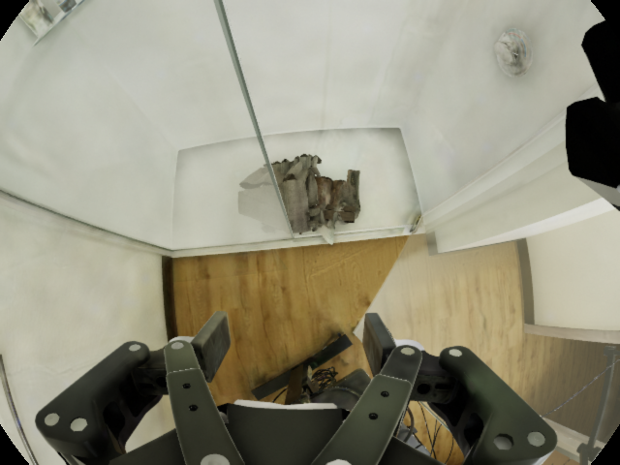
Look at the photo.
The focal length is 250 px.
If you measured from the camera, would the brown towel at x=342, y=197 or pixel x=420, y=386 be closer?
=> pixel x=420, y=386
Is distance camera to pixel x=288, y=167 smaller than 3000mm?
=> Yes
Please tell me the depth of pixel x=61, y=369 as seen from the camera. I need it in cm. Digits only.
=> 42.5
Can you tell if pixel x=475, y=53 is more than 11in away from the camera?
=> Yes
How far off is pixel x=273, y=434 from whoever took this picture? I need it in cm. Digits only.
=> 4.8
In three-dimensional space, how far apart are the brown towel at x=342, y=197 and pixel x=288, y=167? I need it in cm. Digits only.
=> 34.0
